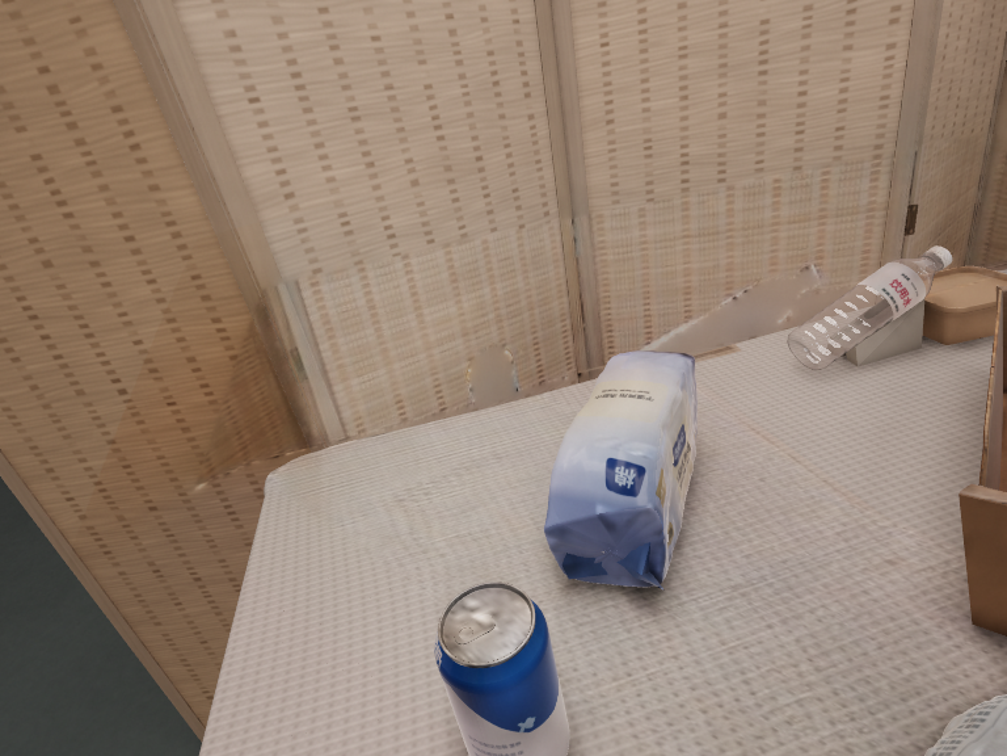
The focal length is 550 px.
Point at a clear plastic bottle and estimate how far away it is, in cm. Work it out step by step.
Location: (826, 345)
Edges: (853, 288), (881, 328)
Span in pixels = sqrt((881 - 853)**2 + (328 - 288)**2) = 49 px
True span ~ 5.6 cm
Depth = focal length * true span / span in pixels = 550 * 5.6 / 49 = 62.9 cm
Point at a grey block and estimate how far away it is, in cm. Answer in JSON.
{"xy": [898, 340], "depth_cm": 67.2}
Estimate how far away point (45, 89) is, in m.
0.604
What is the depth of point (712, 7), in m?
0.814
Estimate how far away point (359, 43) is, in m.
0.698
